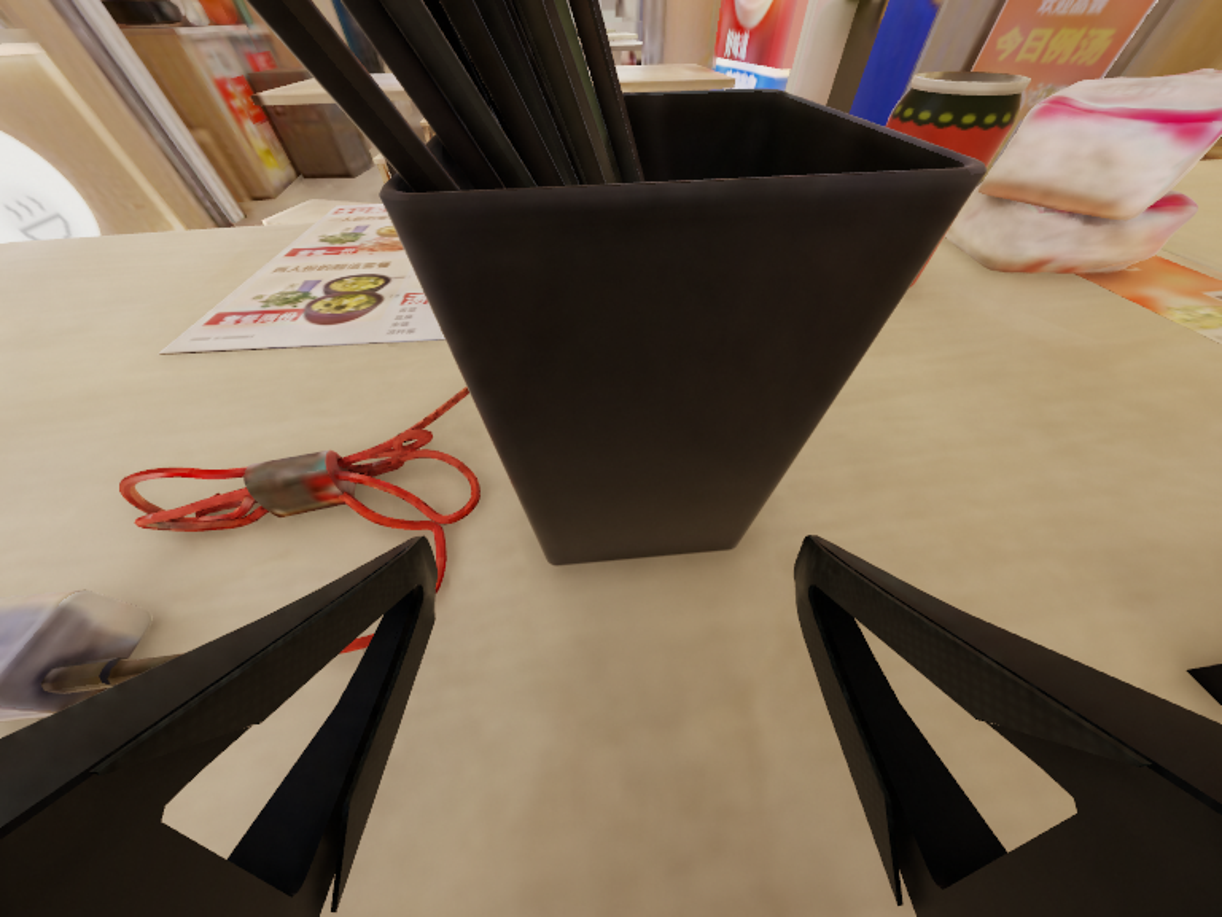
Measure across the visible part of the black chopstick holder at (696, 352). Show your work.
Physical size ≈ 13.1 cm
Edge pixels: (662, 92), (756, 517)
Size in pixels = √((756 − 662)² + (517 − 92)²) = 435 px
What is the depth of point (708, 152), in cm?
11.6
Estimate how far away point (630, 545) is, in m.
0.139
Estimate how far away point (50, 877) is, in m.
0.033
